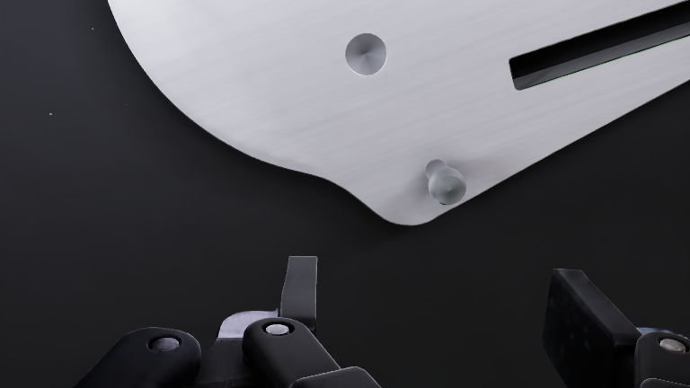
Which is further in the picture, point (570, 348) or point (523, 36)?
point (523, 36)

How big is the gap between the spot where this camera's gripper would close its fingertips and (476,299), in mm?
97

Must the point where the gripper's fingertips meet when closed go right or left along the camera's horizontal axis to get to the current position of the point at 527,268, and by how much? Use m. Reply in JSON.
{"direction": "right", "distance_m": 0.049}

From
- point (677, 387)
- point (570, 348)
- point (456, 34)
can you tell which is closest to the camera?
point (677, 387)

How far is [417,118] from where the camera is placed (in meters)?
0.22

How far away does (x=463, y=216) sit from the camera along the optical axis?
9.92 inches

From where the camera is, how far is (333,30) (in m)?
0.21

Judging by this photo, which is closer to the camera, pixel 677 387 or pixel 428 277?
pixel 677 387

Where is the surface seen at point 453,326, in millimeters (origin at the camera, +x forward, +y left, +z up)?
(264, -42, -52)

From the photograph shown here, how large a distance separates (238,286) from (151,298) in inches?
1.32

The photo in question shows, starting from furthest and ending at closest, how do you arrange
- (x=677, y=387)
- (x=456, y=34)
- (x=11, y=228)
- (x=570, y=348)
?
(x=11, y=228), (x=456, y=34), (x=570, y=348), (x=677, y=387)

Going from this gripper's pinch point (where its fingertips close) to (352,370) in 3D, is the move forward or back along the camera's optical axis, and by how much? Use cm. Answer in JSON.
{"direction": "back", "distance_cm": 7.2}

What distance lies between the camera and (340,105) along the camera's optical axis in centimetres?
21.8

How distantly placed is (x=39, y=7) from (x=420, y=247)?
6.18 inches

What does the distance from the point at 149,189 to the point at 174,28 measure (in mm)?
63

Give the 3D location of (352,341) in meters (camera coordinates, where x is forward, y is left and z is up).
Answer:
(0.265, -0.003, -0.058)

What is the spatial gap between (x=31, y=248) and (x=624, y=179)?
22.0 centimetres

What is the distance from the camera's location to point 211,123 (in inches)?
8.61

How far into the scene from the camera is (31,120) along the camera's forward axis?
0.779 feet

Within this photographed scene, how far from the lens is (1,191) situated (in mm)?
244

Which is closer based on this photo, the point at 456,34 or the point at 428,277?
the point at 456,34

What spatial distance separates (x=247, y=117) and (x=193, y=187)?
0.04m

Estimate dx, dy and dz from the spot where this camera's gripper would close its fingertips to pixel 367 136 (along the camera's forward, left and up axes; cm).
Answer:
(5.0, 1.3, 4.3)

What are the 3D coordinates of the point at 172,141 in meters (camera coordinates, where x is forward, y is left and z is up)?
(0.241, 0.061, 0.019)

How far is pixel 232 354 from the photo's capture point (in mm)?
121

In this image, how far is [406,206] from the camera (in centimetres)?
22.8
